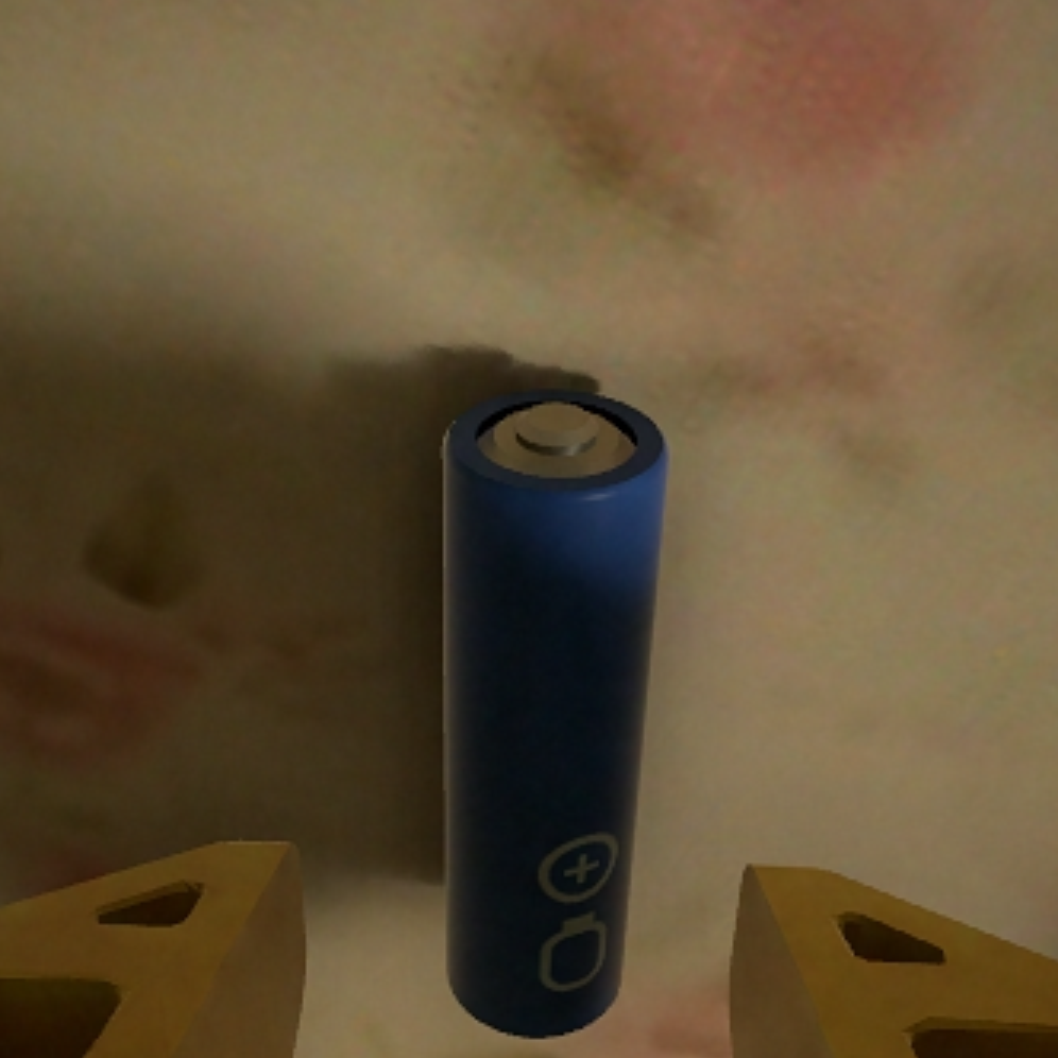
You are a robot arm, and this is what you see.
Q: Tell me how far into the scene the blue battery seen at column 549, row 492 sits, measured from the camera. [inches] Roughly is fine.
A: 3 in
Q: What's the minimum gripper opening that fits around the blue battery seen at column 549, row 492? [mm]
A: 14 mm
